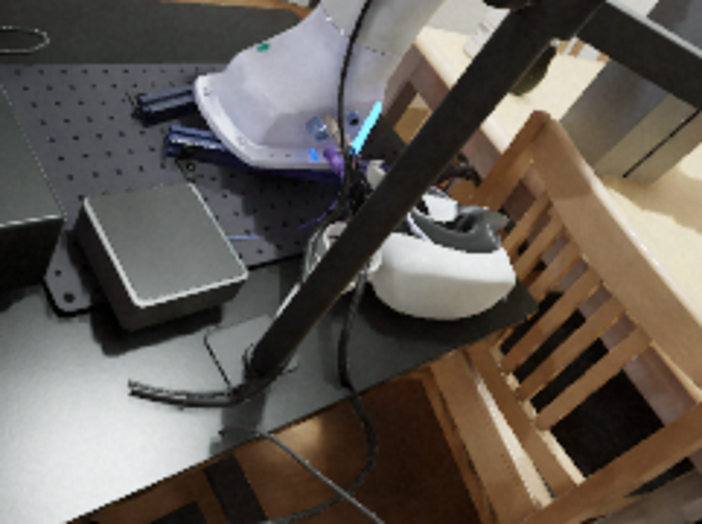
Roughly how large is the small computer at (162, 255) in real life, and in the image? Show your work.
True span ≈ 12.5 cm
Endpoints: (132, 189), (190, 313)
Span in the image = sqrt((190 - 132)^2 + (313 - 189)^2) = 137 px
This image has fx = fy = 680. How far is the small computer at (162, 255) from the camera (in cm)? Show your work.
Distance from the camera = focal length * true span / span in the image = 680 * 12.5 / 137 = 62.0 cm
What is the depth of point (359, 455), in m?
1.508
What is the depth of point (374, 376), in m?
0.654
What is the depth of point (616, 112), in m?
1.114
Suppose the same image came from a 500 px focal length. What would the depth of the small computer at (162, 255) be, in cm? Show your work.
Distance from the camera = focal length * true span / span in the image = 500 * 12.5 / 137 = 45.6 cm
